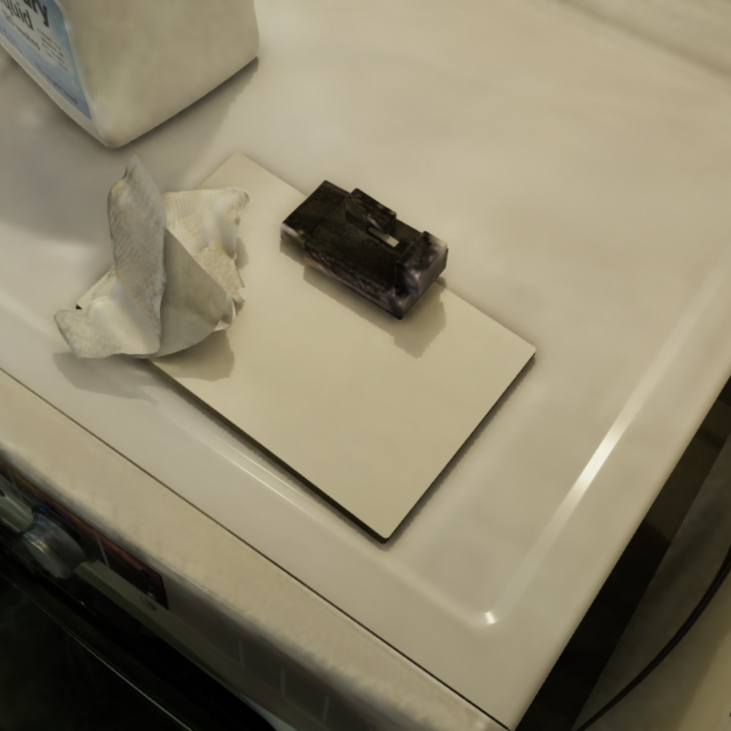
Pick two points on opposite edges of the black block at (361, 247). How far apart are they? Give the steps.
Actual span ~ 6.6 cm
Edges: (339, 283), (387, 207)
Span in the image = sqrt((387 - 339)**2 + (283 - 207)**2) = 90 px
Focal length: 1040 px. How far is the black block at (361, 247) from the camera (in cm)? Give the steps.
Depth = focal length * actual span / span in the image = 1040 * 6.6 / 90 = 76.3 cm
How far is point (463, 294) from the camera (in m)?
0.783
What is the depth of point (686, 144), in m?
0.847
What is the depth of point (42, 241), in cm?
81.2
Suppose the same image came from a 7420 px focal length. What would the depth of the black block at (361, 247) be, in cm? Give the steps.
Depth = focal length * actual span / span in the image = 7420 * 6.6 / 90 = 544.1 cm
